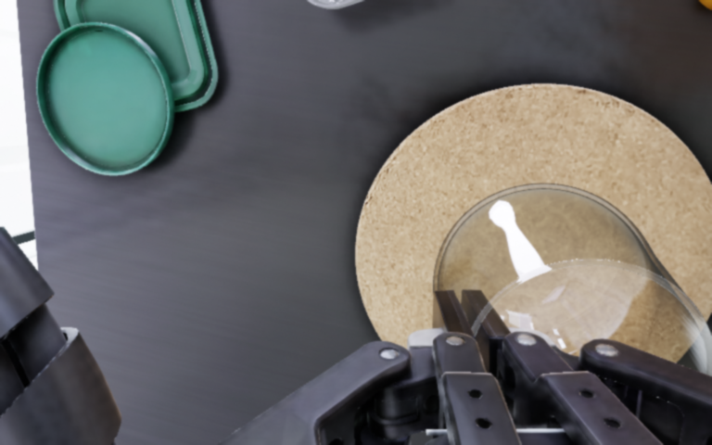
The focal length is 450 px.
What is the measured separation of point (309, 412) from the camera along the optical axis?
94 millimetres

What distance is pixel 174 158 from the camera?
0.276 meters

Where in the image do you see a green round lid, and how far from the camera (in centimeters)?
[116,131], 27.0 centimeters

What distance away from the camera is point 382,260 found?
9.98 inches

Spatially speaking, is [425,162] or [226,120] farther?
[226,120]

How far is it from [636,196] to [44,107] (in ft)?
1.093

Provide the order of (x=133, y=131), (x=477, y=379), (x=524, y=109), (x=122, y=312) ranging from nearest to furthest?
(x=477, y=379) → (x=524, y=109) → (x=133, y=131) → (x=122, y=312)

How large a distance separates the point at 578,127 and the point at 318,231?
0.147 meters

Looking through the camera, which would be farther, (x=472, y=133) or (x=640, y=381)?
(x=472, y=133)

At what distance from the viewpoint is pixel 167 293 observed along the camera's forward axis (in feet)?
0.985

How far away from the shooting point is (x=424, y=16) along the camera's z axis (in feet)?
0.752

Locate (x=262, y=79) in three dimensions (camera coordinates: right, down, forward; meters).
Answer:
(-0.052, -0.080, 0.254)

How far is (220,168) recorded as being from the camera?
10.69 inches

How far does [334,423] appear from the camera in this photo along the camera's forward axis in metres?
0.095

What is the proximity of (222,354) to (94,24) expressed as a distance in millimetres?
212

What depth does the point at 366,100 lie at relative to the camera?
0.245 m

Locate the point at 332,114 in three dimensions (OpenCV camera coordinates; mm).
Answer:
(-13, -60, 250)

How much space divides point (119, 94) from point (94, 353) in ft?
0.612
